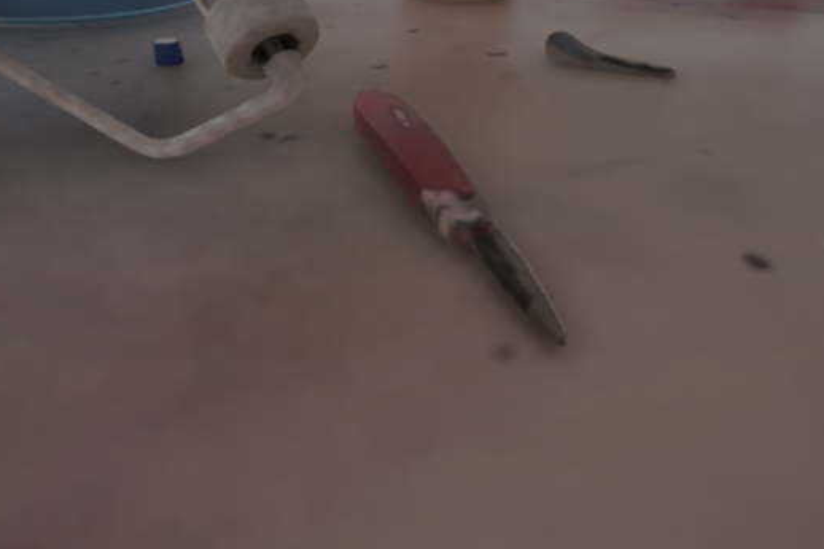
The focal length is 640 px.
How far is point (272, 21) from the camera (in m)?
0.22
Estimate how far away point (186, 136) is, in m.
0.23
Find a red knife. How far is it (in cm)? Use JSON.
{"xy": [468, 226], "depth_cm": 25.5}
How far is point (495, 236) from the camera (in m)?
0.26
